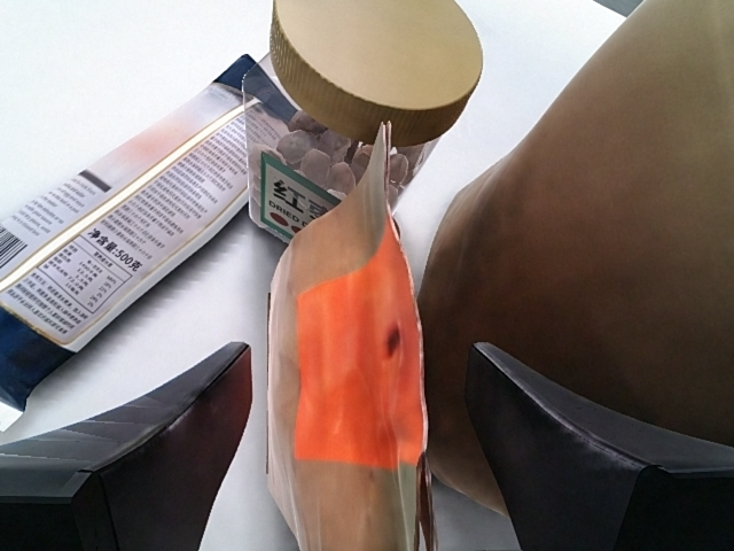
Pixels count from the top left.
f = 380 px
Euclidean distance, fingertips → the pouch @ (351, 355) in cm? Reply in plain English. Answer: Roughly 1.0 cm.
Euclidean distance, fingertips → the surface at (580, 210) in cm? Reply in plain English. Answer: Roughly 8.6 cm.
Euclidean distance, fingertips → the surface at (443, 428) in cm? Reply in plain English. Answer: Roughly 10.8 cm.
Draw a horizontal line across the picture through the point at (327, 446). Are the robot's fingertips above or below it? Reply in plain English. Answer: The robot's fingertips appear above the point at (327, 446) in the picture.
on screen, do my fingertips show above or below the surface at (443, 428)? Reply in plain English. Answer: In the image, the fingertips are above the surface at (443, 428).
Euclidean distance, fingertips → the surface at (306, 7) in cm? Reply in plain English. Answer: Roughly 14.2 cm.
